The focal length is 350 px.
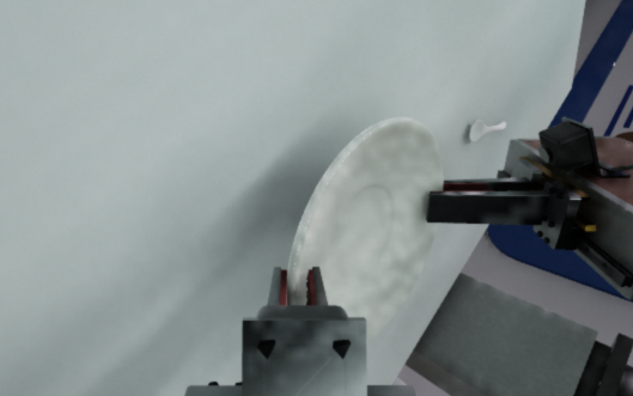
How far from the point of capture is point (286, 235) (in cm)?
22.7

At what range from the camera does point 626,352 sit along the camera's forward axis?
42.1 cm

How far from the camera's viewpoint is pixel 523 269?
5.492 ft

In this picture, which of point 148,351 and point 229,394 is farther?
point 148,351

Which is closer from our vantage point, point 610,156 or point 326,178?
point 326,178

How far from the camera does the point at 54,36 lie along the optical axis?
0.365 feet

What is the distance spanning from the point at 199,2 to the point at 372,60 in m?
0.132

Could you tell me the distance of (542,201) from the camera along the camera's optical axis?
24.0 cm

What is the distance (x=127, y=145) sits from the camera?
139mm

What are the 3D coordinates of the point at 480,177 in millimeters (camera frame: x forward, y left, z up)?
(477, -214, 27)

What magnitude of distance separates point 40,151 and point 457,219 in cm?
24.0

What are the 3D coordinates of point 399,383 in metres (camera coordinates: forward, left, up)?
(0.895, -0.202, -0.463)

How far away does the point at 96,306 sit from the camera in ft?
0.485

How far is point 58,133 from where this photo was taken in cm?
12.0

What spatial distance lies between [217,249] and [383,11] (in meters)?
0.188

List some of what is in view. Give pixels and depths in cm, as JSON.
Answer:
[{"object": "white spoon", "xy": [474, 131], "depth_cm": 40.5}]

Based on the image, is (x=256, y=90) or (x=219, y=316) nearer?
(x=256, y=90)

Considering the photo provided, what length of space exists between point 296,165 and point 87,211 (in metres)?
0.116
